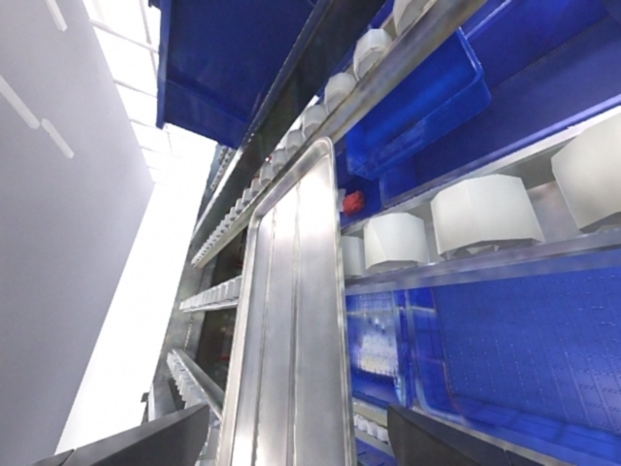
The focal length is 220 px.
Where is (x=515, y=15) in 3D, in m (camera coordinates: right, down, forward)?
(0.446, -0.474, 0.472)

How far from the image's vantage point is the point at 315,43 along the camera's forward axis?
0.730 feet

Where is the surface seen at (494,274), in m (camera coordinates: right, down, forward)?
(0.072, 0.016, 0.085)

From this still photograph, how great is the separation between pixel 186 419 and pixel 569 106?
0.800 metres

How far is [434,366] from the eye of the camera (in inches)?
20.19

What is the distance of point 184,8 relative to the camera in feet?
0.988

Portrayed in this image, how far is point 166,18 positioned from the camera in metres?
0.303

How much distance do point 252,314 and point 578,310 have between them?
22.77 inches

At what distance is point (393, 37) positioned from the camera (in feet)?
0.563

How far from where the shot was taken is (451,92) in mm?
507

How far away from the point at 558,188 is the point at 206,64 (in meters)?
0.477

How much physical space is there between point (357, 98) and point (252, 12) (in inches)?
10.26

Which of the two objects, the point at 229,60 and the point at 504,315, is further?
the point at 504,315

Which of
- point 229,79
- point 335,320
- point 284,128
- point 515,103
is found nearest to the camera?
point 335,320

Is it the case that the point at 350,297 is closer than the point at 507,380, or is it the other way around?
the point at 507,380

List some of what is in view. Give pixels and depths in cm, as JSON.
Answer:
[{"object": "silver tray", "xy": [281, 415], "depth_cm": 12.7}]

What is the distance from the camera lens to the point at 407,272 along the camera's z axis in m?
0.098

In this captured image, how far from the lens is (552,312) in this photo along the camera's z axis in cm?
41.9
